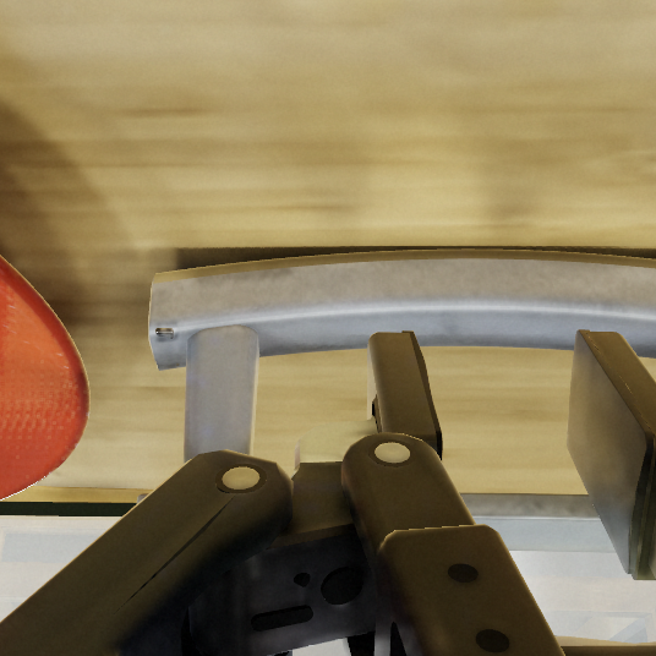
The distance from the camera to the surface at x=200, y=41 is 17 centimetres.
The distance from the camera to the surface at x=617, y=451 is 15 centimetres.
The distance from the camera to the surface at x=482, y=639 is 9 centimetres.
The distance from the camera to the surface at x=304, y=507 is 13 centimetres.
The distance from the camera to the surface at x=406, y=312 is 22 centimetres.
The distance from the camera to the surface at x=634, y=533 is 15 centimetres.
